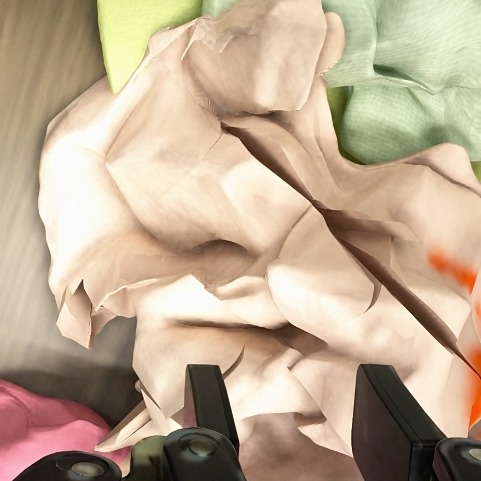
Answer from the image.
> Check whether the end effector's approach axis comes within 4 centimeters of the surface at (286, 425).
No
> How far must I push the gripper forward so the fingertips line up with the surface at (89, 346)? (in cm) Round it.
Approximately 16 centimeters
> How far past the fingertips, in the pointing direction, is the surface at (286, 425)? (in cm) Round it.
Approximately 11 centimeters
> How far is the surface at (89, 346) laterally from where the fingertips are? (in cm) Round it.
Left: 5 centimeters
